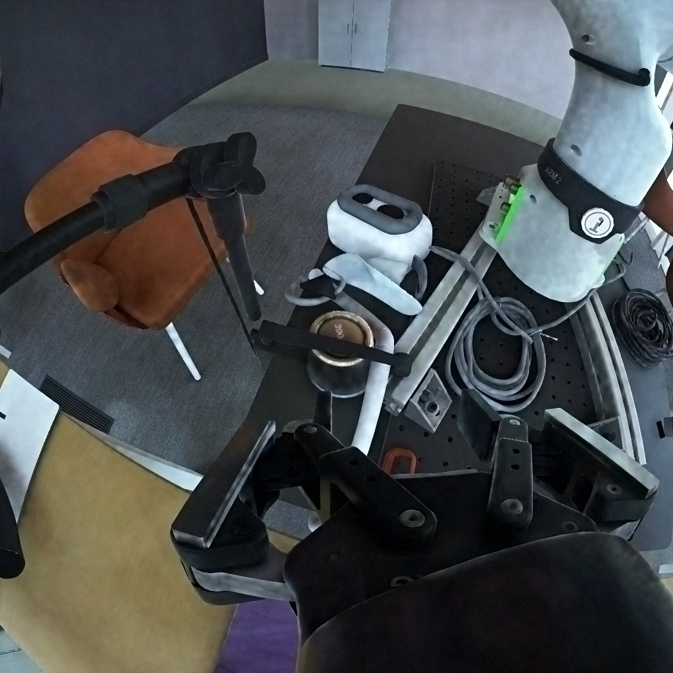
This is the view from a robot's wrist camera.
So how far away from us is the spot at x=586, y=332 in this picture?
35.3 cm
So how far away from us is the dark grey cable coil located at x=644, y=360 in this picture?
35.8 cm
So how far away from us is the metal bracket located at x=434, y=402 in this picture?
30.7 cm
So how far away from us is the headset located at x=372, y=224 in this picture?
36.3 cm
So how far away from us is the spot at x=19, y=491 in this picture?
32.0 cm
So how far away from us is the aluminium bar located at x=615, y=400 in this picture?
27.8 cm
